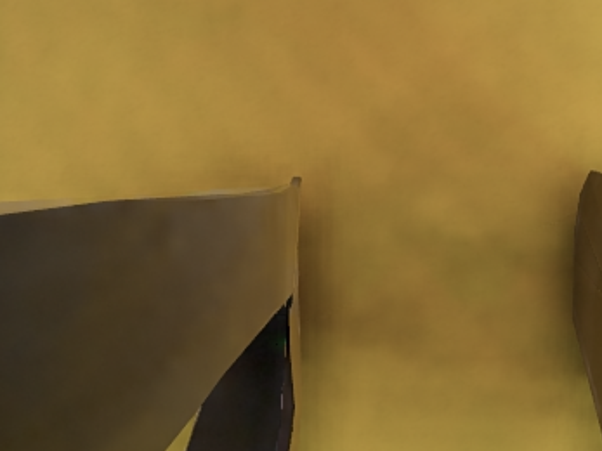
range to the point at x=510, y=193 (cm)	8.4
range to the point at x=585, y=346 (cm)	7.9
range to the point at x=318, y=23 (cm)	8.6
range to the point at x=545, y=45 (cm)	8.3
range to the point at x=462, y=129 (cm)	8.5
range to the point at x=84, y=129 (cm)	8.9
